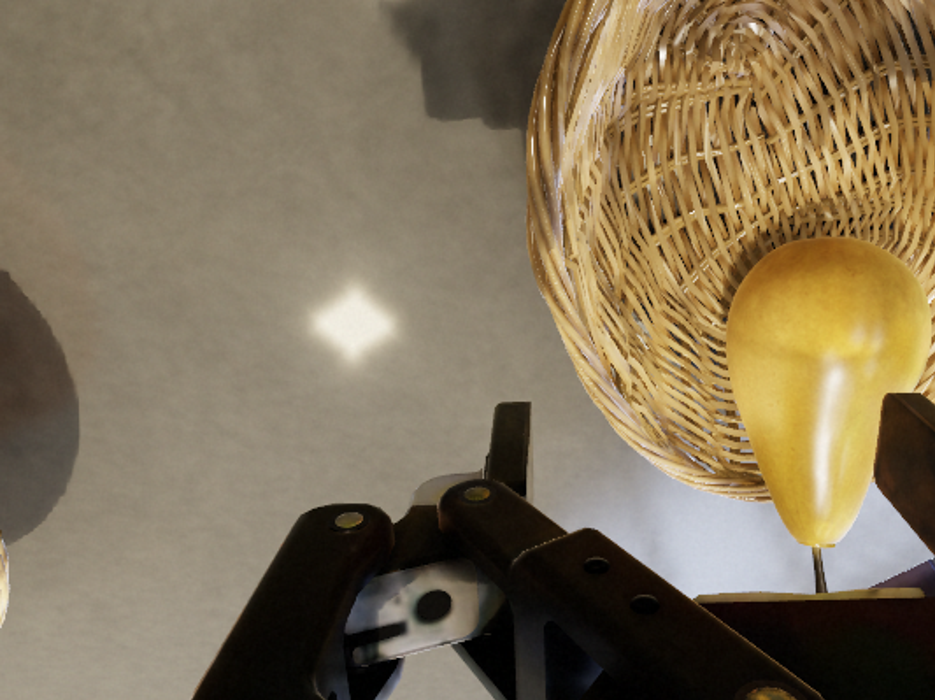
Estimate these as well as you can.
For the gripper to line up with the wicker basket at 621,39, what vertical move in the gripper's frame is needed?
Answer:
0.080 meters up
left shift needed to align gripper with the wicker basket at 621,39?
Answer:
yes
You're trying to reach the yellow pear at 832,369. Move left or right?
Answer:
right
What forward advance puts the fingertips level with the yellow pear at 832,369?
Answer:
0.062 meters
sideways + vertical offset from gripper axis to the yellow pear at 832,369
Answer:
0.053 meters right and 0.012 meters down
